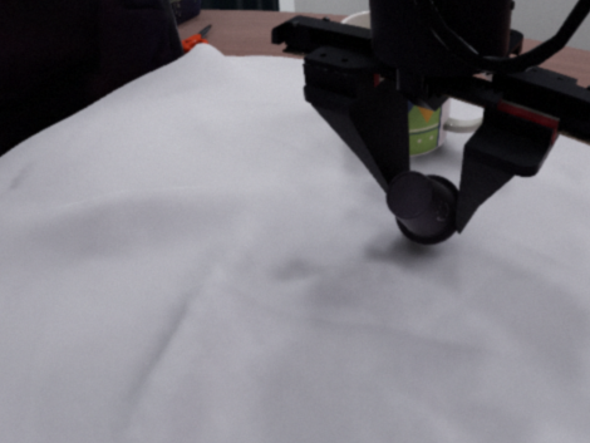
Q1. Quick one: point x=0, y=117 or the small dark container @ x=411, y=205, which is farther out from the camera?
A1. point x=0, y=117

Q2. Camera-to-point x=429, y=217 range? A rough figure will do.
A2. about 22 cm

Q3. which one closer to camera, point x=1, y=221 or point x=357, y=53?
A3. point x=357, y=53

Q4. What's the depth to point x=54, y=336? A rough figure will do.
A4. about 22 cm

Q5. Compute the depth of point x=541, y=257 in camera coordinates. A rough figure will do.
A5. about 24 cm

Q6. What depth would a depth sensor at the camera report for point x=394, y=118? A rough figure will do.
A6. about 23 cm

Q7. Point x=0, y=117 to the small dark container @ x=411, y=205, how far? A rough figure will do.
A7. about 37 cm

